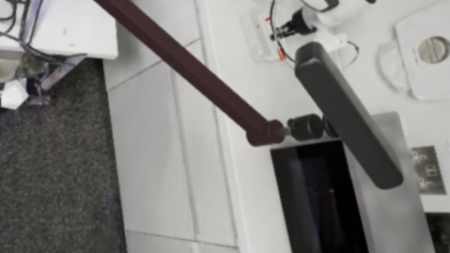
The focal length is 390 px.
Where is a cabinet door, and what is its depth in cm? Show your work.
Position in the image: (168, 192)
Edge pixels: (136, 76), (160, 234)
Size in pixels = sqrt((160 - 136)**2 + (234 - 76)**2) = 160 px
True size ~ 59.2 cm
Distance = focal length * true size / size in pixels = 390 * 59.2 / 160 = 144.3 cm
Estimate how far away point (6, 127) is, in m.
1.59
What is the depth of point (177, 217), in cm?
130.3
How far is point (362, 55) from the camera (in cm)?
135.0
